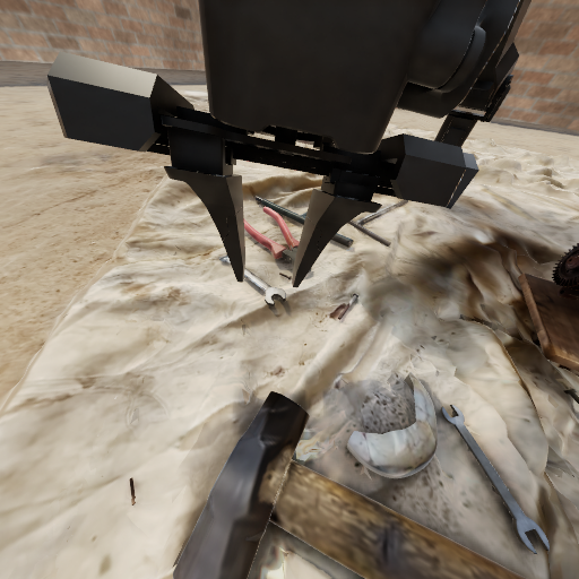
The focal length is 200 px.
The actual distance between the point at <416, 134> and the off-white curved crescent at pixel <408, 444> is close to 1595 millimeters.
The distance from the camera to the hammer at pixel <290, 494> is 124 millimeters.
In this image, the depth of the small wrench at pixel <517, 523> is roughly 132 millimeters.
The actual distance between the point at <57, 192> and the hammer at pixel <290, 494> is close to 606 millimeters.
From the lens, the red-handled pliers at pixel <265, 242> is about 298 millimeters away.
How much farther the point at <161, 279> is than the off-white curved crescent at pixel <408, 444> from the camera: 106 millimeters.
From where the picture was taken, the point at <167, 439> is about 159 millimeters away.
